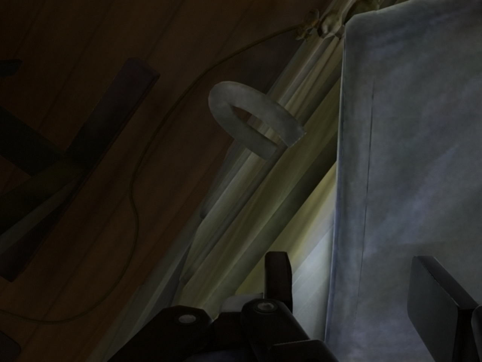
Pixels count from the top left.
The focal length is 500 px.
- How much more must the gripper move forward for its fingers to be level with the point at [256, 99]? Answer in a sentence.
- The forward offset of the point at [256, 99] from the gripper's fingertips along the gripper's axis is 28 mm.
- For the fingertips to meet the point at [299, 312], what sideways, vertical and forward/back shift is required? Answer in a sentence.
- The move that takes the tool tip to the point at [299, 312], in its own frame, is 11 mm to the left, 35 mm down and 42 mm forward.
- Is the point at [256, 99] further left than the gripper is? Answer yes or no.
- Yes
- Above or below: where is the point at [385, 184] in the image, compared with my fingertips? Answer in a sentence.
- In the image, the point at [385, 184] is above the fingertips.
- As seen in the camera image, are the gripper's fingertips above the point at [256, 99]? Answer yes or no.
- No.
